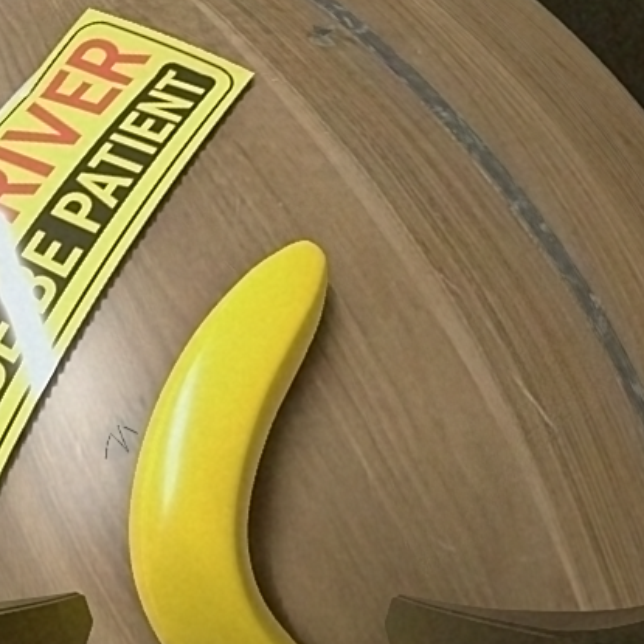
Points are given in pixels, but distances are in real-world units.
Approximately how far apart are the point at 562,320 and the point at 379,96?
145 mm

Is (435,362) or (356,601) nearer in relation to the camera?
(356,601)

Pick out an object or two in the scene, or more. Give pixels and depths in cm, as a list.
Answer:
- bumper sticker [22,258]: 14.6 cm

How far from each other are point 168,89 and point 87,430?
15.8 centimetres

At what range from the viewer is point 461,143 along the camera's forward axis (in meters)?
0.226

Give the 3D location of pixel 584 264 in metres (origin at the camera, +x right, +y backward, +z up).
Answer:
(0.142, -0.221, 0.032)

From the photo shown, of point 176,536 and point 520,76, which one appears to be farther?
point 520,76

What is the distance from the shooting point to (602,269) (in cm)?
22.4

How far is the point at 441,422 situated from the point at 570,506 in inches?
3.02

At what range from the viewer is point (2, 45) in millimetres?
186

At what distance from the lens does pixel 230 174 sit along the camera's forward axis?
0.184m

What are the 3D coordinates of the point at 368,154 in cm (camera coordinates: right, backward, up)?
(2.3, -20.6, 7.8)

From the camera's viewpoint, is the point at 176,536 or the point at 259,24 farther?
the point at 259,24

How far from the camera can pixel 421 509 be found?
155 millimetres

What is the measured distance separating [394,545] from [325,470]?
3.8 cm

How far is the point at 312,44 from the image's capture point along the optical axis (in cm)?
23.0

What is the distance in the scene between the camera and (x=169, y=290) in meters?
0.160

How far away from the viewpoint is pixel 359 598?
139 millimetres
